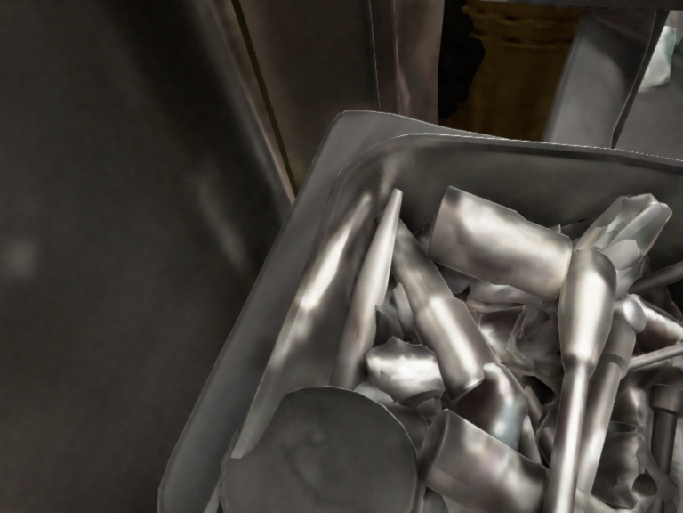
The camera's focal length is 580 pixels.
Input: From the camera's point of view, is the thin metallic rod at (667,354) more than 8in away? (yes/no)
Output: No.
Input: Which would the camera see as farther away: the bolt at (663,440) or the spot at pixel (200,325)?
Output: The spot at pixel (200,325).
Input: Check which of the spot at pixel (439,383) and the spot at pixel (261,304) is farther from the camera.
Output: The spot at pixel (261,304).
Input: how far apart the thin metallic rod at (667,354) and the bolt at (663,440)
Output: 0.9in.
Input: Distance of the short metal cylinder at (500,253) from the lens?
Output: 5.9in.
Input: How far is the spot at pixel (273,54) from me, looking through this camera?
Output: 9.7in.
